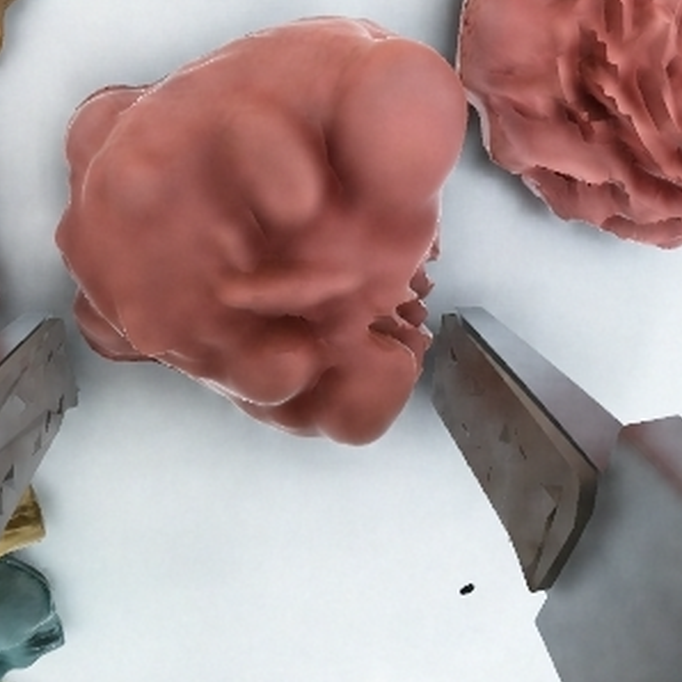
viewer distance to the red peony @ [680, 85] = 4.2 cm
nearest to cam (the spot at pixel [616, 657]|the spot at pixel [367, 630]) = the spot at pixel [616, 657]
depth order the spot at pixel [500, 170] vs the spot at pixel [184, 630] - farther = the spot at pixel [184, 630]
